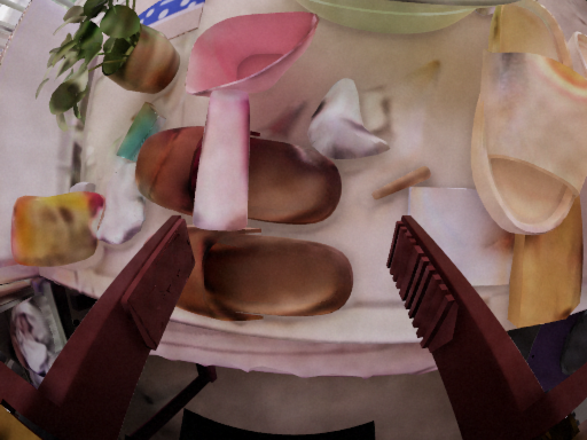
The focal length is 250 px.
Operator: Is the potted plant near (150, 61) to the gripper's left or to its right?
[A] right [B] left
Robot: [B]
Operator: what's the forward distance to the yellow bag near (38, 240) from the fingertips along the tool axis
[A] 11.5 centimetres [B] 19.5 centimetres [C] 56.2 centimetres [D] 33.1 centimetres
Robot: [A]
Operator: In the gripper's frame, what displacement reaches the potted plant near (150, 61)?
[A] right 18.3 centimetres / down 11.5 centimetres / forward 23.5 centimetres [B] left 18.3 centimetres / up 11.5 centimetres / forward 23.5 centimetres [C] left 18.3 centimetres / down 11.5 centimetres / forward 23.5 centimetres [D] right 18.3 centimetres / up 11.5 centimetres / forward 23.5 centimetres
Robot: [B]
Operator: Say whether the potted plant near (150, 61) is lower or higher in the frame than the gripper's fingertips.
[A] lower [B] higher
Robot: [B]
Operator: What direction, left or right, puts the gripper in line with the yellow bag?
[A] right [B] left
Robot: [B]
